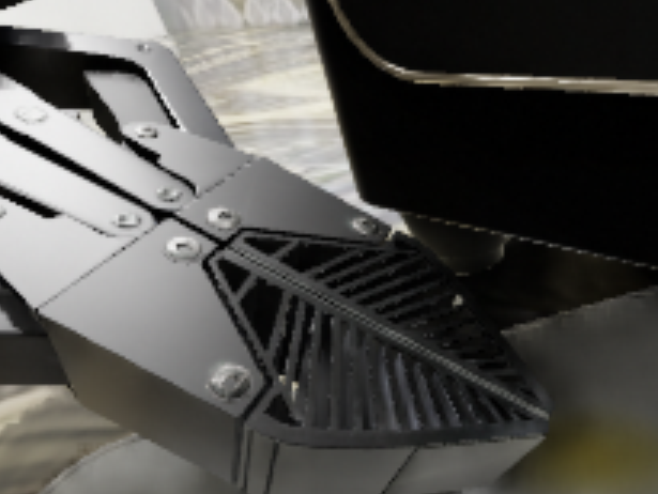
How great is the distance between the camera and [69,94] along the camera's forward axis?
137 mm

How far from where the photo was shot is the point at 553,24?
0.238ft

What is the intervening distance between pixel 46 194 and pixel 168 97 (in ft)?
0.140

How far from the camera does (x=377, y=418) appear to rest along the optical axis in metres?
0.069

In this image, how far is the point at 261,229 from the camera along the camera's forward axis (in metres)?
0.094

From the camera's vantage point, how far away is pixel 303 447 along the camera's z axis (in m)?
0.065

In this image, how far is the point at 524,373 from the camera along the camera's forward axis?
0.254 ft

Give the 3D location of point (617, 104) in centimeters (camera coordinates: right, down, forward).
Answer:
(5.6, -2.7, 8.3)

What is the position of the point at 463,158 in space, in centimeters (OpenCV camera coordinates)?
(3.7, -2.0, 11.7)

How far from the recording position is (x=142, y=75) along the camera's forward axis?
0.133 m

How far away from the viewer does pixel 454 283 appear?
3.59 inches

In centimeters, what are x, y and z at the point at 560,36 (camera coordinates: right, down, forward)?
(3.8, -3.2, 7.2)

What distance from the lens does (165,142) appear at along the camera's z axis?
0.106 metres
